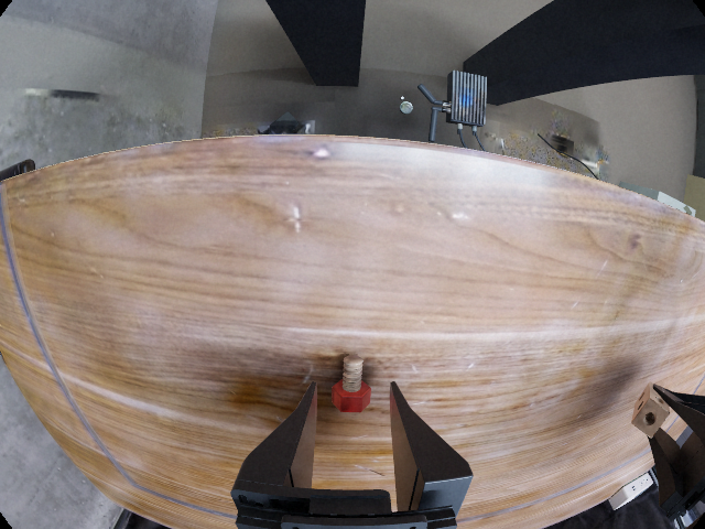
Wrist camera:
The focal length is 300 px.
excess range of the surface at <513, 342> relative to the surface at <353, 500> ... 95 mm
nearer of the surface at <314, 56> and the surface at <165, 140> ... the surface at <314, 56>
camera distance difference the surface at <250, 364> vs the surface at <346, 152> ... 47 mm
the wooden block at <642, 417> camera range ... 148 mm
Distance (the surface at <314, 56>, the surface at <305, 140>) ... 596 mm
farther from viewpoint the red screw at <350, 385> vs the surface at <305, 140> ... the red screw at <350, 385>
